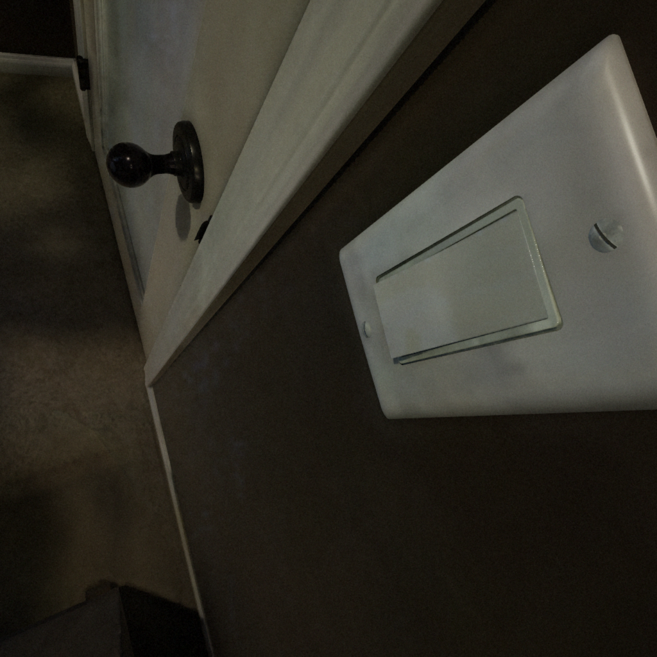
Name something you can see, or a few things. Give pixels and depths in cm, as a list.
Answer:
- light switch rocker [435, 308]: 13.4 cm

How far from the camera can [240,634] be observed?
64.4 centimetres

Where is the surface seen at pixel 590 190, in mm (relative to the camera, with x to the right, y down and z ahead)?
(54, -29, 90)

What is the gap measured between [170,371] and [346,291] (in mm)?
634

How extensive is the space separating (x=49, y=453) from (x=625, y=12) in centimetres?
124.1

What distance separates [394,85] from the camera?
134 mm

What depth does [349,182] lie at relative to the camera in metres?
0.17

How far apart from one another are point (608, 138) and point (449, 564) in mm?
152

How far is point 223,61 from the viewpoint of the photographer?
10.79 inches

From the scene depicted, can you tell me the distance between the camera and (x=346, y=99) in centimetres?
14.6

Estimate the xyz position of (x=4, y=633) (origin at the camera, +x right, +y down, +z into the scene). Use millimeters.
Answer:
(-694, 653, 935)

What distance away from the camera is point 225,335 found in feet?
1.27

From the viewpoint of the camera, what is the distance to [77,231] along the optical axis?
1.16 metres

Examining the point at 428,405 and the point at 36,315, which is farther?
the point at 36,315

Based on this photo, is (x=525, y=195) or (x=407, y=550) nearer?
(x=525, y=195)

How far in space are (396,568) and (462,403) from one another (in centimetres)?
11.1

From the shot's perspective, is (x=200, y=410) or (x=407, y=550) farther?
(x=200, y=410)

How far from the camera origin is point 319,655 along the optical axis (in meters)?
0.33
